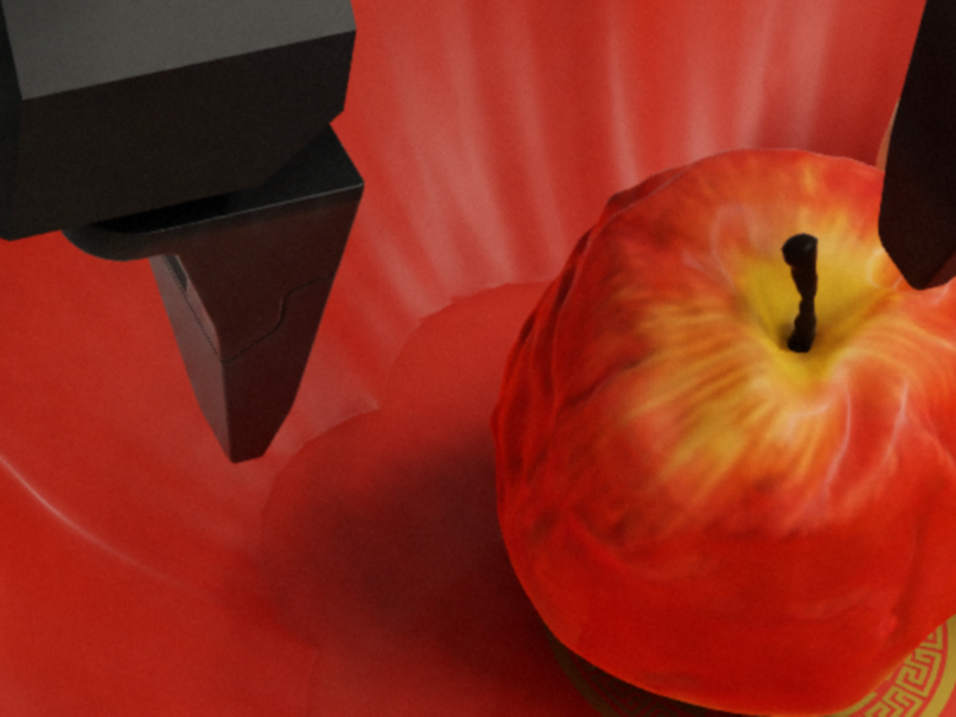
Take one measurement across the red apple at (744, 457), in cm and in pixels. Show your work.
Real span ≈ 7.4 cm
Opposite edges: (703, 706), (796, 148)
Apparent span = √((796 − 703)² + (706 − 148)²) = 566 px
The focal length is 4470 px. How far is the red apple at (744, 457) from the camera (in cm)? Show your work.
Distance from the camera = focal length × real span / apparent span = 4470 × 7.4 / 566 = 58.4 cm
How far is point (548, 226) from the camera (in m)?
0.667
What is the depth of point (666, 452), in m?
0.559
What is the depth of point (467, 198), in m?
0.665
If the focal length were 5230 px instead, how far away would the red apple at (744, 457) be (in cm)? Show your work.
Distance from the camera = focal length × real span / apparent span = 5230 × 7.4 / 566 = 68.4 cm
